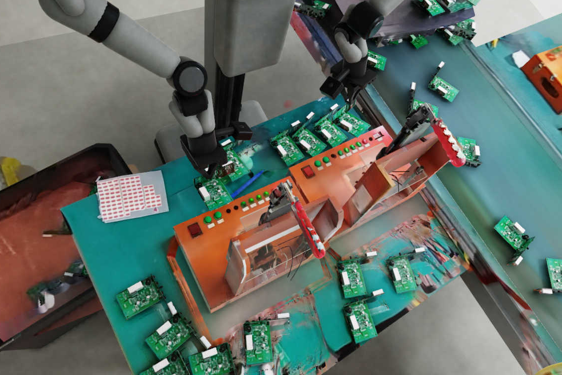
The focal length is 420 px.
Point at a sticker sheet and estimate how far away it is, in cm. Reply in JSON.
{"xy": [127, 198], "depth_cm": 99.9}
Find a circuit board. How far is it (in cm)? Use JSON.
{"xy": [347, 271], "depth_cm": 101.4}
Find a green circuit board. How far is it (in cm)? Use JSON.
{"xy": [216, 198], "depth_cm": 91.9}
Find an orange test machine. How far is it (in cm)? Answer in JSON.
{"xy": [364, 185], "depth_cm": 85.3}
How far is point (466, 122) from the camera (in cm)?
123.4
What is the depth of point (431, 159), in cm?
92.1
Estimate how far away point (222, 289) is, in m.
0.88
